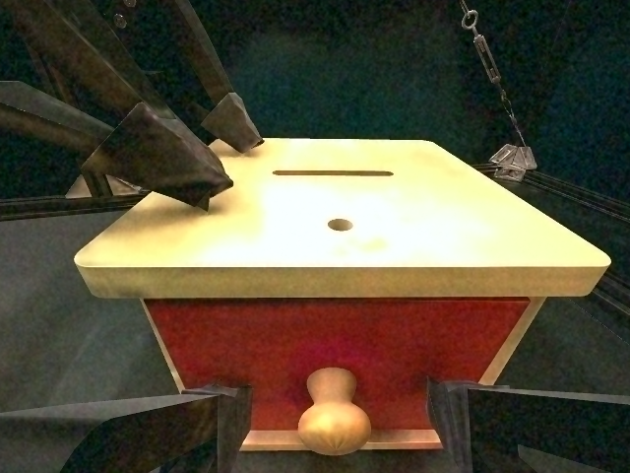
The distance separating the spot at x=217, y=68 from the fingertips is 16.2 cm.
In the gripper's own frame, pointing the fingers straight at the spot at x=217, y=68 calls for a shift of 5.9 cm to the left and 14.8 cm up.
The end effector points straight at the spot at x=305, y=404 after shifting 1.3 cm to the left and 1.0 cm down.
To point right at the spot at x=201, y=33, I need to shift 6.7 cm to the left and 16.5 cm up.
